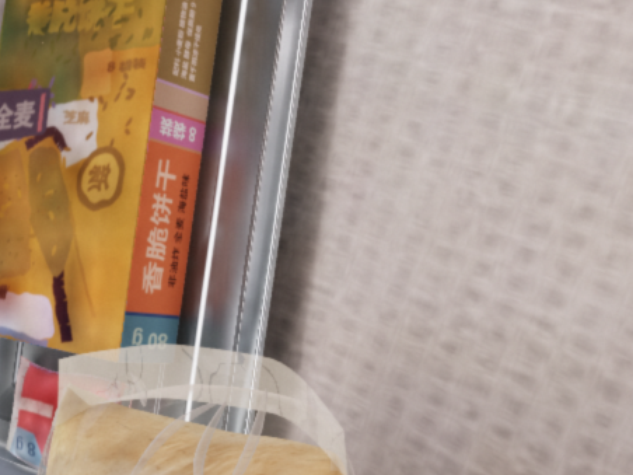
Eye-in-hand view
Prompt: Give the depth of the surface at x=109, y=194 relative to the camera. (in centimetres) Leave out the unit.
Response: 33.3

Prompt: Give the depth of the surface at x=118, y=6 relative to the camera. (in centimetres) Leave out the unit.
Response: 34.1

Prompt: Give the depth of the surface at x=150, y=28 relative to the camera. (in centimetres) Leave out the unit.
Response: 33.1

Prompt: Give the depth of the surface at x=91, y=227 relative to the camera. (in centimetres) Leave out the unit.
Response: 33.6

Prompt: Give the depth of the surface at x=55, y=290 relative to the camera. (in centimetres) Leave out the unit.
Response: 34.3

